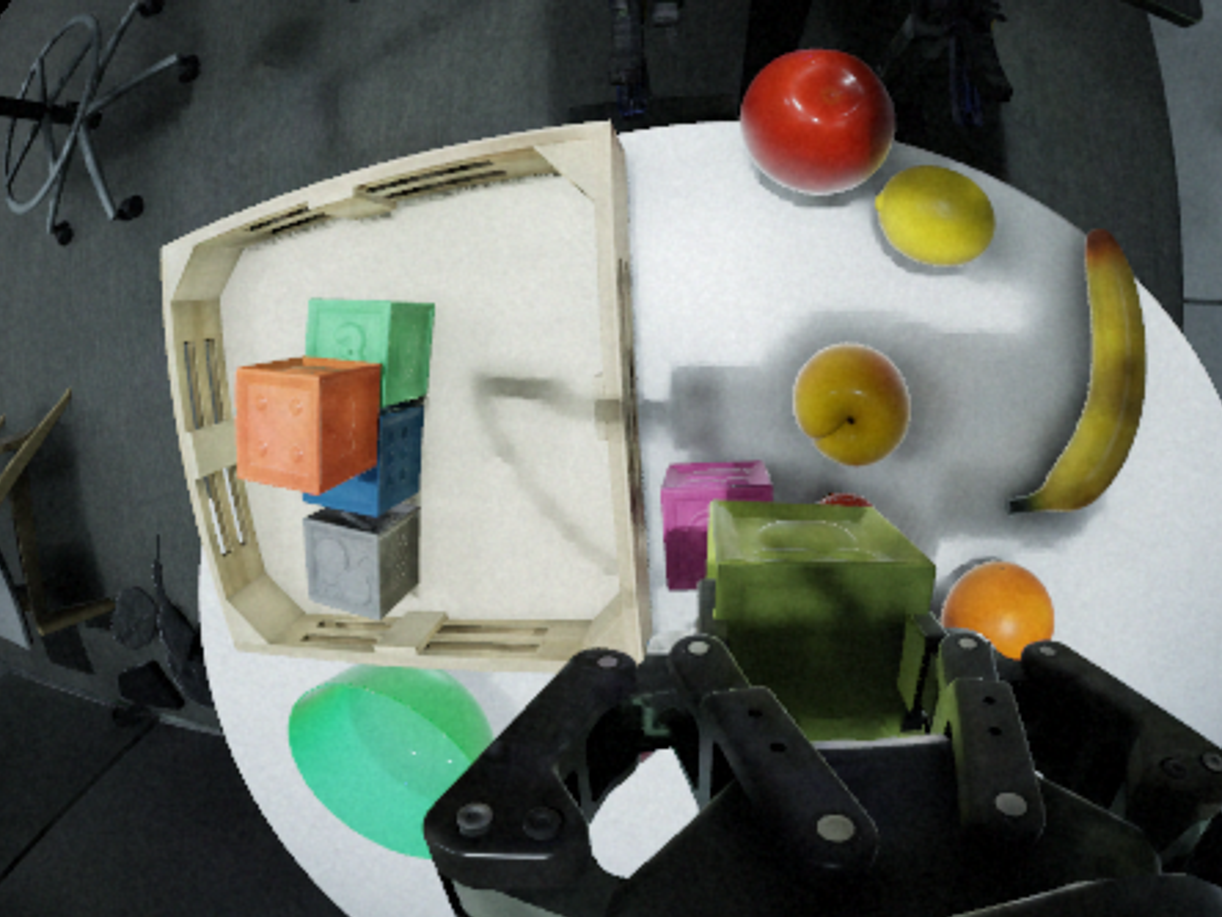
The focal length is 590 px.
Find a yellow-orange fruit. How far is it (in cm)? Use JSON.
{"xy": [851, 397], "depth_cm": 25.9}
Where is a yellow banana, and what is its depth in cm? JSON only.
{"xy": [1116, 298], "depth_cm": 25.6}
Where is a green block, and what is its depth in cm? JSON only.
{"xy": [403, 378], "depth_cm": 28.8}
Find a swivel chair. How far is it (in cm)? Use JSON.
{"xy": [125, 210], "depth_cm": 84.2}
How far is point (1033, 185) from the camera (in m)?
0.873
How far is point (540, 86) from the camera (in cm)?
85.5
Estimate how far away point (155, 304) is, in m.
0.983
